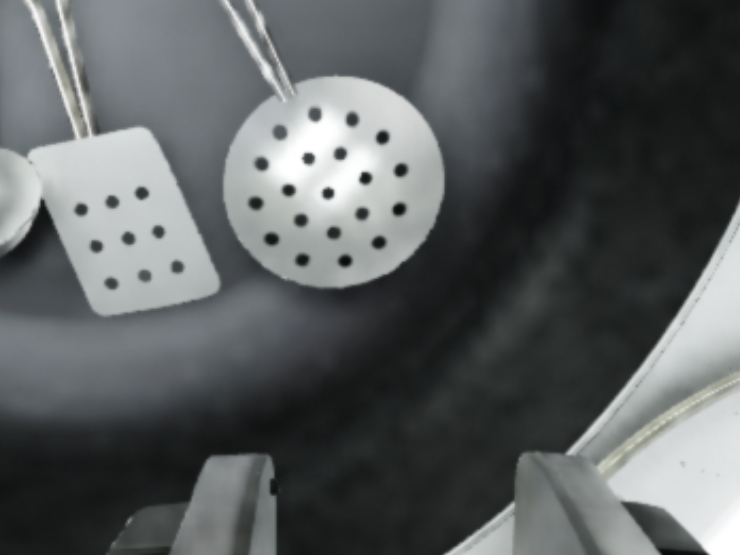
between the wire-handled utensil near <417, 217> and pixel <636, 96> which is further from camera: The wire-handled utensil near <417, 217>.
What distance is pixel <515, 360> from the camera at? 18.7 centimeters.
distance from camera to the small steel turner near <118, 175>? 23.5 centimeters.
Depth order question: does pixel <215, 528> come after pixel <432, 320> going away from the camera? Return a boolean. False
